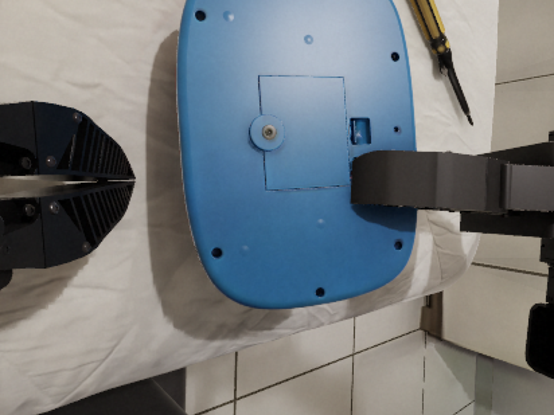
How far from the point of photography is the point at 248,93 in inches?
7.40

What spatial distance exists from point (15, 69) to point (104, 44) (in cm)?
4.2

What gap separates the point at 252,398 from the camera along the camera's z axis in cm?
109.2

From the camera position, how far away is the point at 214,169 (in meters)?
0.185

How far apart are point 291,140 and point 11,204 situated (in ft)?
0.389

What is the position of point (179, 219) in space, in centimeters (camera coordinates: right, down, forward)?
(-5.8, 0.7, 23.6)

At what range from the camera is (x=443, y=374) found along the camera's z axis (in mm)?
1750

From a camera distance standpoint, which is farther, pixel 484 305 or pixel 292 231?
pixel 484 305

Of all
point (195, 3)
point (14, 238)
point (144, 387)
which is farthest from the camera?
point (144, 387)

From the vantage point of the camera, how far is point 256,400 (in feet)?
3.614

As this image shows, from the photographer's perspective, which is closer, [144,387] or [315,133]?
[315,133]

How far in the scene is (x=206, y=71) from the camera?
0.600 ft

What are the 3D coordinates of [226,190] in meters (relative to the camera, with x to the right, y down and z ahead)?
(-0.024, -0.008, 0.186)

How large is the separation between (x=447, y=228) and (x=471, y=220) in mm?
186

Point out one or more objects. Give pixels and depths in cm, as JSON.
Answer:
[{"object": "blue battery cover", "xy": [319, 140], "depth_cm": 19.7}]

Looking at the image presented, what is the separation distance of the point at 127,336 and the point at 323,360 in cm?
114.0

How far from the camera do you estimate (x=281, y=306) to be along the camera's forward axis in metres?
0.195

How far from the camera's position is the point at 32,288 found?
0.633 feet
